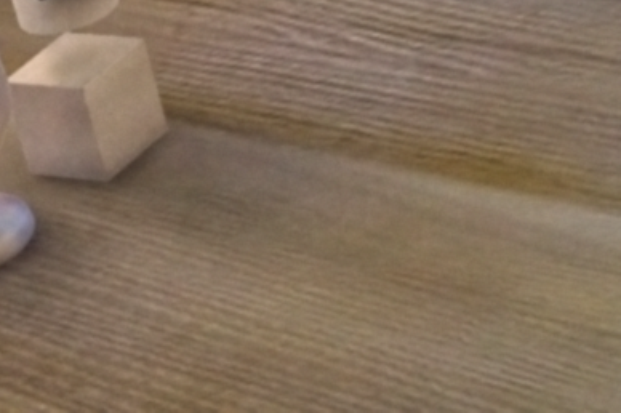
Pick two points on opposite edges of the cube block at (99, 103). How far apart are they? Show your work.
Real size ≈ 4.1 cm
Endpoints: (16, 126), (156, 88)
Apparent size = √((156 − 16)² + (126 − 88)²) = 145 px
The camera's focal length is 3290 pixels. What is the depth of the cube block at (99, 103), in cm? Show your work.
Distance = focal length × real size / apparent size = 3290 × 4.1 / 145 = 93.0 cm
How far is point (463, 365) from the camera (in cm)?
78.0
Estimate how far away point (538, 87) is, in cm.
90.0
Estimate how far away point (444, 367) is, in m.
0.782
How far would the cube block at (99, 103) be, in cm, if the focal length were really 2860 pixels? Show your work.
Distance = focal length × real size / apparent size = 2860 × 4.1 / 145 = 80.9 cm
